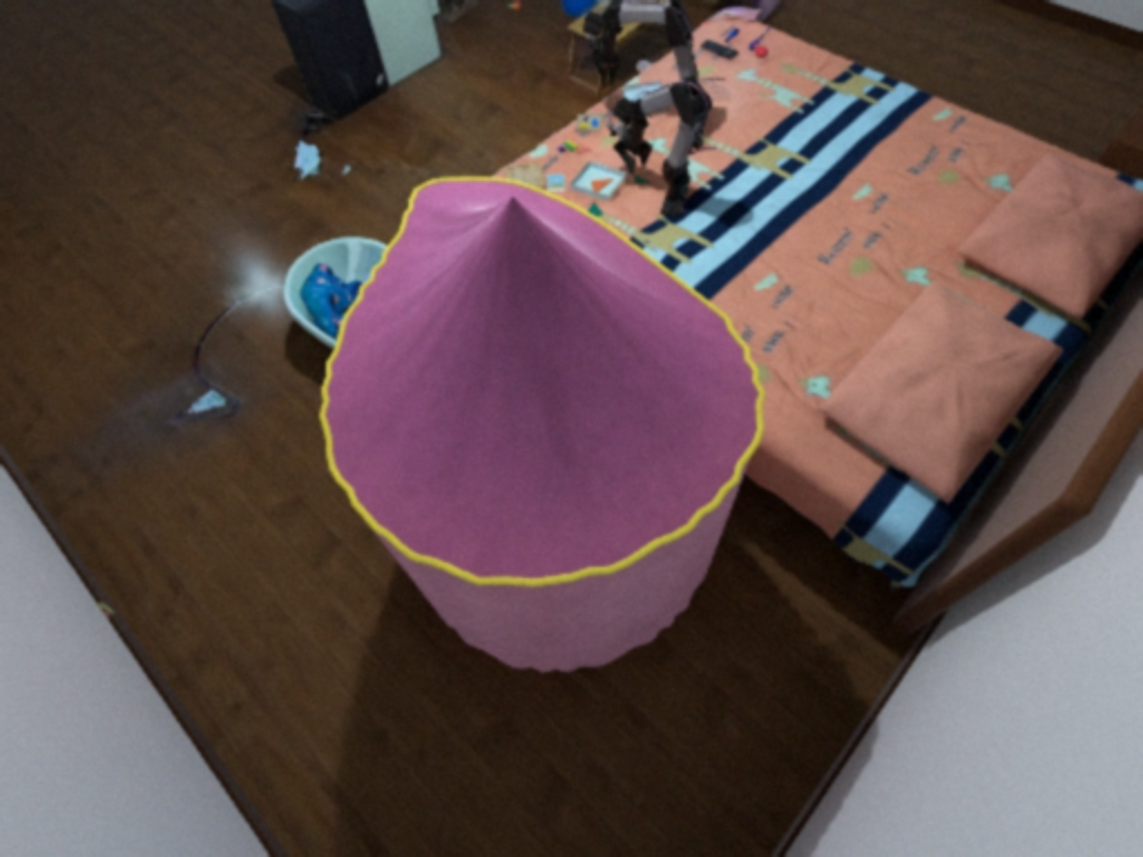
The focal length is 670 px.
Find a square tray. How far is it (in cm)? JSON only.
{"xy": [590, 172], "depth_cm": 262.6}
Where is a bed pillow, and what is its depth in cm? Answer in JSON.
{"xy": [961, 382], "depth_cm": 187.4}
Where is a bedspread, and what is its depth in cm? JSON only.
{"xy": [746, 85], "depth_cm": 283.5}
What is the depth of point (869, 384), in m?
1.910
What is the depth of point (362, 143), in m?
3.493
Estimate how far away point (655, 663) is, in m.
2.090
